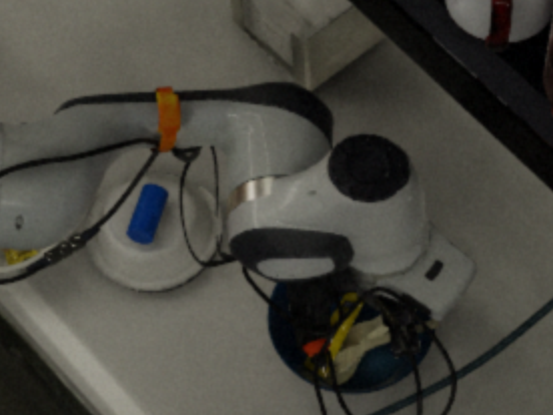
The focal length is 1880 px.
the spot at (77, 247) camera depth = 171 centimetres.
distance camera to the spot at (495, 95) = 138 centimetres.
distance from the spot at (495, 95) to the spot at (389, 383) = 59 centimetres.
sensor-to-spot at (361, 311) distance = 202 centimetres.
